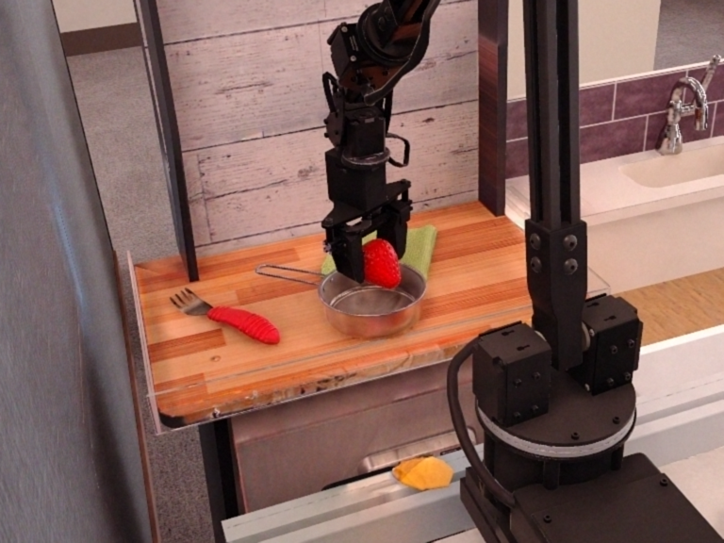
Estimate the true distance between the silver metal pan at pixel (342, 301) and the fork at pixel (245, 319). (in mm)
~96 mm
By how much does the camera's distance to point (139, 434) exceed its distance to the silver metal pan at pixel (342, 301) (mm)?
~612 mm
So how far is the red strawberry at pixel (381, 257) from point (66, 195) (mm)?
~490 mm
